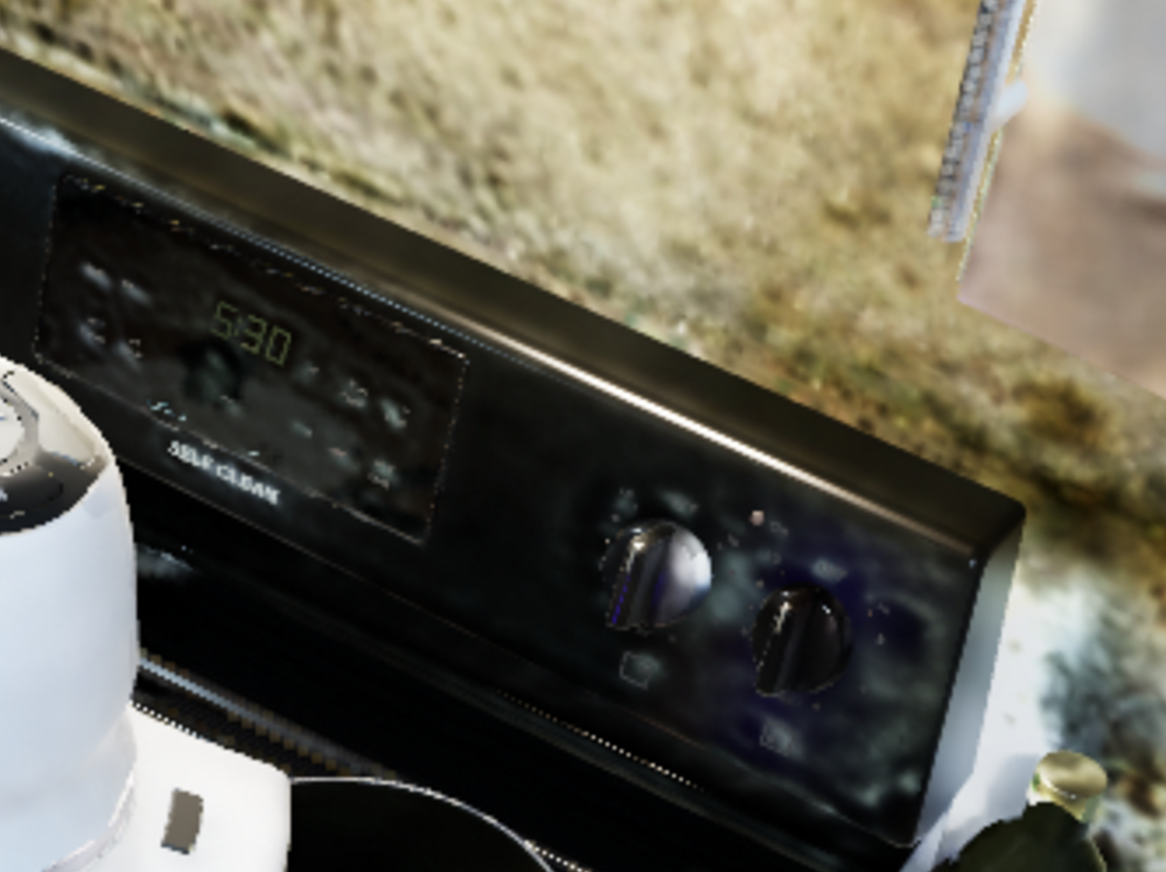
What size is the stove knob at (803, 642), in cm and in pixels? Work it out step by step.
Real size ≈ 5.0 cm
Endpoints: (797, 581), (808, 693)
Apparent size = √((808 − 797)² + (693 − 581)²) = 113 px
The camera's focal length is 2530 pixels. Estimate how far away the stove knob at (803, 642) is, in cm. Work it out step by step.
Depth = focal length × real size ÷ apparent size = 2530 × 5.0 ÷ 113 = 111.9 cm
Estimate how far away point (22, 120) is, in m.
1.215
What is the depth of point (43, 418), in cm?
60.2
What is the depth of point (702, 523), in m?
1.121
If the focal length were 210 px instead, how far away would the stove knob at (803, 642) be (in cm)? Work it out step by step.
Depth = focal length × real size ÷ apparent size = 210 × 5.0 ÷ 113 = 9.3 cm
